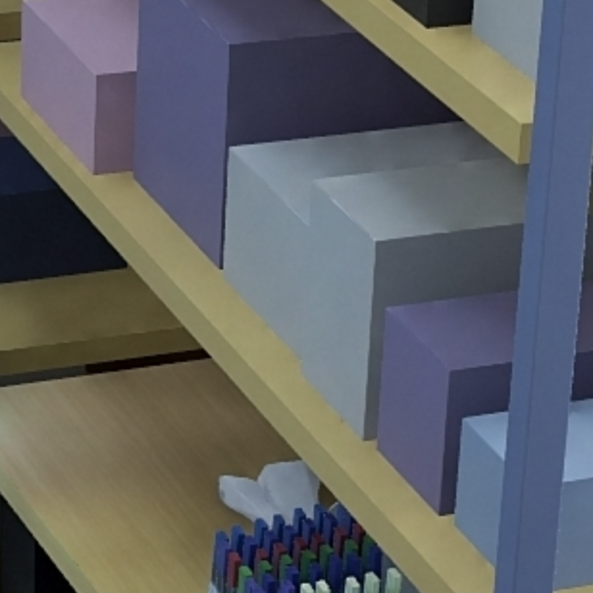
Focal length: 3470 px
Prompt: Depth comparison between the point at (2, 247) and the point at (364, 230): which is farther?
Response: The point at (2, 247).

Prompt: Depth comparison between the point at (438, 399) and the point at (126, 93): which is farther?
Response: The point at (126, 93).

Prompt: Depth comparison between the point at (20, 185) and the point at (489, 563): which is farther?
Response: The point at (20, 185).

